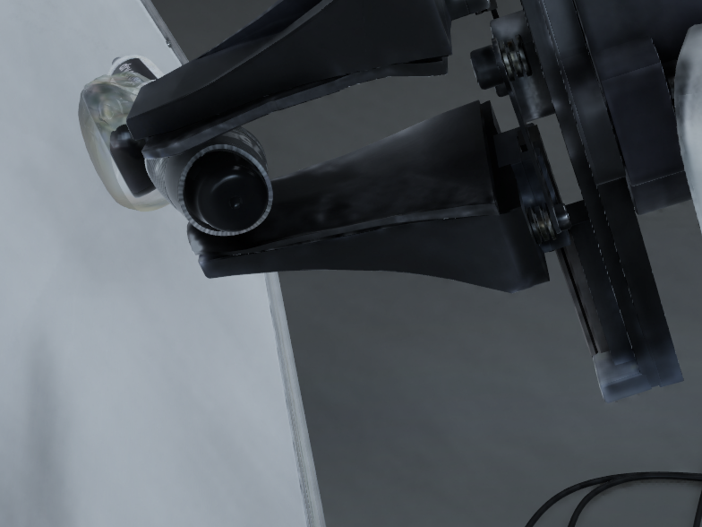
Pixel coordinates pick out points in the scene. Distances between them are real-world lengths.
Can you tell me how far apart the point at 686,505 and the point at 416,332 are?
0.573 meters

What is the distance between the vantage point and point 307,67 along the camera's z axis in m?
0.252

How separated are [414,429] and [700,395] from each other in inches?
17.61

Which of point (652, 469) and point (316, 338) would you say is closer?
point (652, 469)

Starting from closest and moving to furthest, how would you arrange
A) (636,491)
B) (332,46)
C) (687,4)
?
(687,4) → (332,46) → (636,491)

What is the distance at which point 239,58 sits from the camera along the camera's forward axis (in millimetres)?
271

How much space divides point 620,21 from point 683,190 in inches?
1.51

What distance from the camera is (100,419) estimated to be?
0.401m

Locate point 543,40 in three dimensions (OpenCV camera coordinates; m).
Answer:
(0.035, -0.040, 0.239)

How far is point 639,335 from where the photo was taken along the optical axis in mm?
288

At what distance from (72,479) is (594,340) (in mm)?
148

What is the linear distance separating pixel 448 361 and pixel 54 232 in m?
1.630

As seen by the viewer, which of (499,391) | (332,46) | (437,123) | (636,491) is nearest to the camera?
(332,46)

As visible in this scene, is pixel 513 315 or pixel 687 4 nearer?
pixel 687 4

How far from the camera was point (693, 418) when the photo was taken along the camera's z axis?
192.0 centimetres

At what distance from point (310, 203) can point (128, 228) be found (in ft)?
0.927

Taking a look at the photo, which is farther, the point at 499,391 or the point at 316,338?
the point at 316,338

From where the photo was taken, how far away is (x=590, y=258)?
0.940ft

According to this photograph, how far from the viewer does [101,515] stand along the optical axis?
36.3 cm

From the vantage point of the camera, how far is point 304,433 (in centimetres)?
65.6

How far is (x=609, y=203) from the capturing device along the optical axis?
0.255 meters

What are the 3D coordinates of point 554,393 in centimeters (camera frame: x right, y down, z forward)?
(30.4, 19.4, 197.5)

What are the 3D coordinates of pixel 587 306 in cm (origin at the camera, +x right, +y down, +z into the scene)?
(5.3, 1.0, 29.4)
